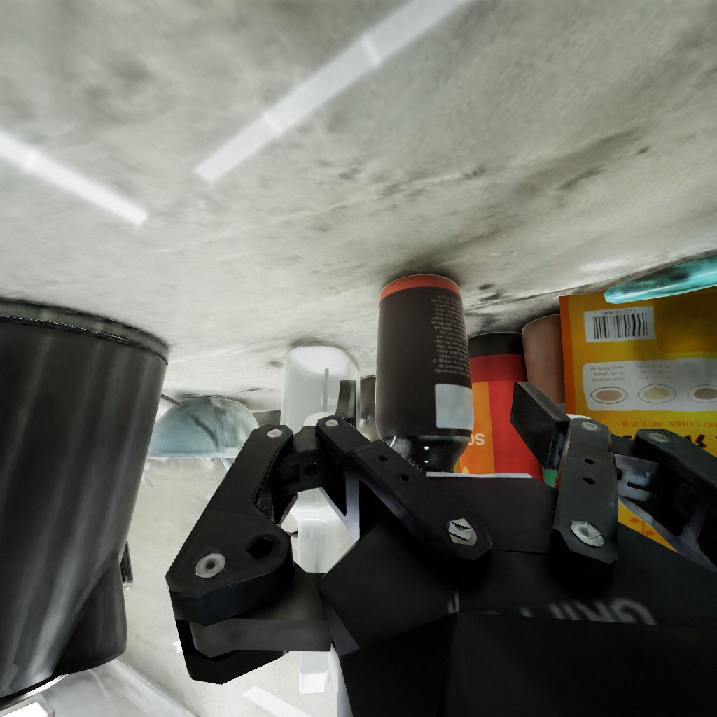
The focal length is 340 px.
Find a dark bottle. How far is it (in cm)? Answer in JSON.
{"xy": [409, 423], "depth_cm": 16.3}
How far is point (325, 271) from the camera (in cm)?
18.8
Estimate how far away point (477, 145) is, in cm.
11.2
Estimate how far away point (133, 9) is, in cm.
7.9
